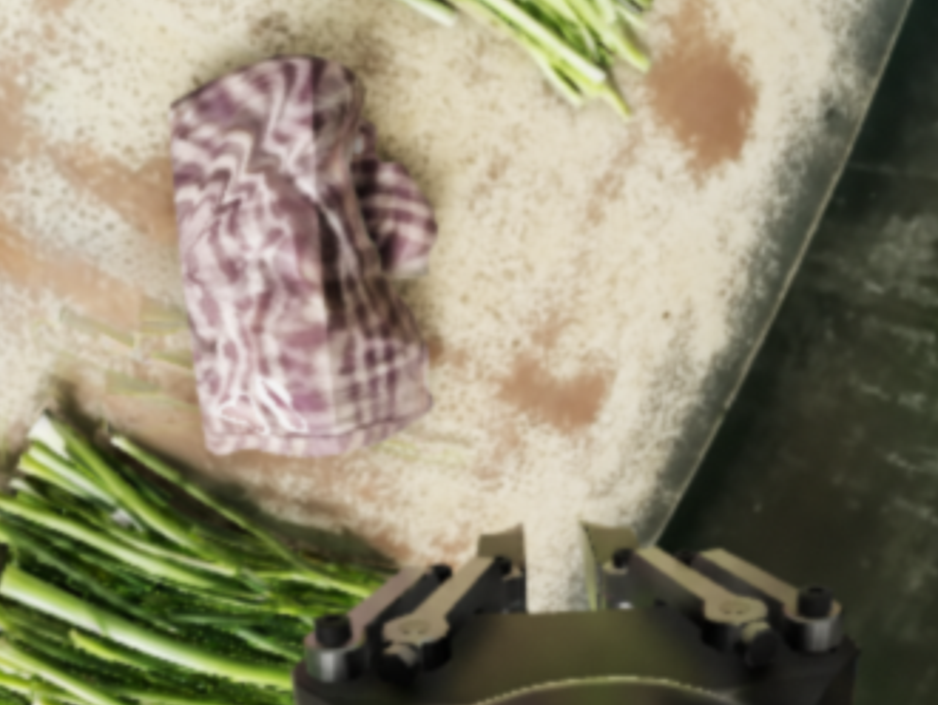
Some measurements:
Q: Operator here: in the gripper camera, should I jog up or down to aim at the purple plaid cloth @ <336, 339>?
A: Up
Q: In a straight line, how far is point <262, 677> from the fingertips? Give it in meters. Roughly is fine.
A: 0.21m
Q: how far left or right do the fingers have to go to be in line with the purple plaid cloth @ <336, 339>
Give it in meters. Roughly is fine.
A: Left by 0.09m
Q: i need the depth for the purple plaid cloth @ <336, 339>
Give it in meters. Roughly is fine.
A: 0.33m
